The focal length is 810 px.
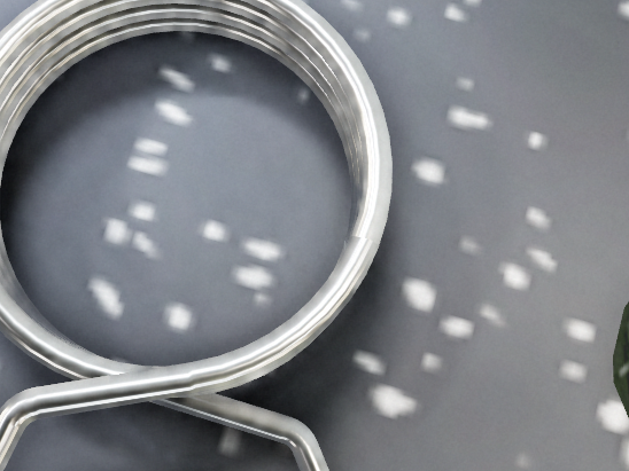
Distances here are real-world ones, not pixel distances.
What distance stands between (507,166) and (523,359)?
2.9cm

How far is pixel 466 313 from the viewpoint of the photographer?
0.394ft

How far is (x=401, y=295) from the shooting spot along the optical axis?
0.120 m

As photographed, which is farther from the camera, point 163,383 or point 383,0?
point 383,0

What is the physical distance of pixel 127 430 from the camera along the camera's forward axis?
0.373 ft

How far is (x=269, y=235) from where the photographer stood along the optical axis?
12.0 cm

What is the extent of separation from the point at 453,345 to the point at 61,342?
55mm

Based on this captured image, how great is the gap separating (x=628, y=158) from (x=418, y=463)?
0.056 meters

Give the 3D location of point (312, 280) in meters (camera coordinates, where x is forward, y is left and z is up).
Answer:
(0.119, 0.000, -0.007)

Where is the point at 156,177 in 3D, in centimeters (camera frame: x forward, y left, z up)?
(12.0, 2.4, 0.9)

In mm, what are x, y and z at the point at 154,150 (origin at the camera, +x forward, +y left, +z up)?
(121, 24, 13)

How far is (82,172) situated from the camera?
11.9 centimetres

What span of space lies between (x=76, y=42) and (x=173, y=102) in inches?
0.65

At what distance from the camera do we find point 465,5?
0.128 meters

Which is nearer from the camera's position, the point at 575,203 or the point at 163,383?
the point at 163,383

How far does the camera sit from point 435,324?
119mm

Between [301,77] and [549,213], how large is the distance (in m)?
0.042

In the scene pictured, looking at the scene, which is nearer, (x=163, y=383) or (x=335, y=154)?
(x=163, y=383)

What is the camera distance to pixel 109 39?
0.393 ft

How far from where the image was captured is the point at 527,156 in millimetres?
125
